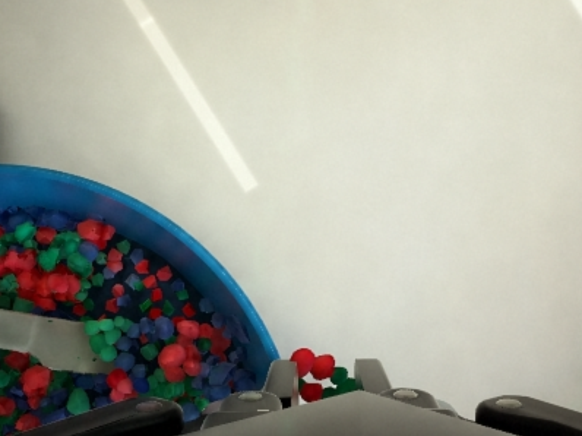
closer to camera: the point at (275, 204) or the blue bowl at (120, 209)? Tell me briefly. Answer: The blue bowl at (120, 209).
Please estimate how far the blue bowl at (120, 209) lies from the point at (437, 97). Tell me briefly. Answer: Straight line: 0.126 m.
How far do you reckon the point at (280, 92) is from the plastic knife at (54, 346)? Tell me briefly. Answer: Close to 0.120 m.
